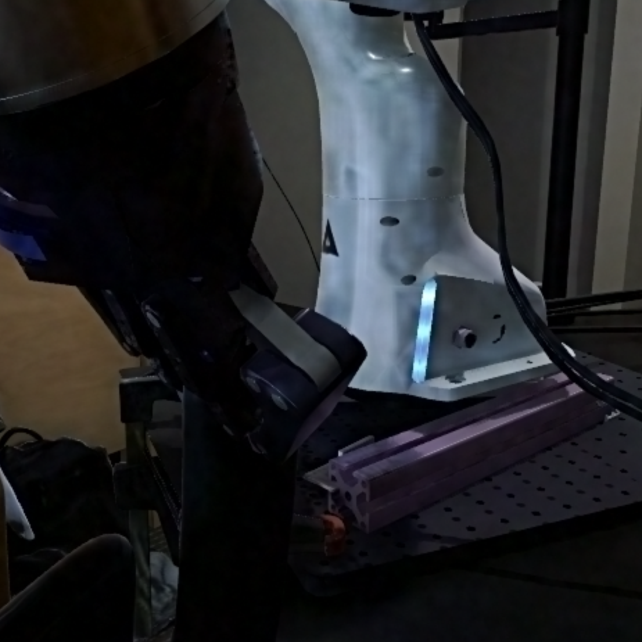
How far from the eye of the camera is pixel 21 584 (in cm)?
141.2

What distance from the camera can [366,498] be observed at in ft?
1.468

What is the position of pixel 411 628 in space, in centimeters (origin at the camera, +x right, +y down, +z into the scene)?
(4.8, 16.4, 38.7)

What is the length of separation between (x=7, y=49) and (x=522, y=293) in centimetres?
37.8

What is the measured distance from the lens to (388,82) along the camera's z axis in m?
0.489

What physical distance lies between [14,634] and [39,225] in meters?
0.095

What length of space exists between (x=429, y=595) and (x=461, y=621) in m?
0.026

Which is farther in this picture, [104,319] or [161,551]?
[161,551]

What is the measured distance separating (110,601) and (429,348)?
31.9cm

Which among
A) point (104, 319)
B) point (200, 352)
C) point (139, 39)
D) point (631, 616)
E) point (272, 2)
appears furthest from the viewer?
point (272, 2)

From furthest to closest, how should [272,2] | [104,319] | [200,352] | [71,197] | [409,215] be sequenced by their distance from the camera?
[272,2], [409,215], [104,319], [200,352], [71,197]

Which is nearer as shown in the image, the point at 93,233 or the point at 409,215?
the point at 93,233

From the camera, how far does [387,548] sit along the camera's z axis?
1.435ft

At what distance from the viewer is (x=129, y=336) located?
241 mm

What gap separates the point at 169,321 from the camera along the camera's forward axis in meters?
0.202

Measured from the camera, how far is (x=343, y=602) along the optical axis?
1.337 feet

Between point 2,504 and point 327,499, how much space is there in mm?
386

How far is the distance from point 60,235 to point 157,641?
58.34 inches

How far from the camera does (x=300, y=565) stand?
0.422 meters

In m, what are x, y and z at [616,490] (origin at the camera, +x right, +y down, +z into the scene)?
(0.207, 0.118, 0.515)

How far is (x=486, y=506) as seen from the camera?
19.22 inches

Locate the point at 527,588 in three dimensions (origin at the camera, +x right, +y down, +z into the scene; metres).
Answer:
(0.119, 0.155, 0.424)

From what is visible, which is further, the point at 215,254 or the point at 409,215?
the point at 409,215
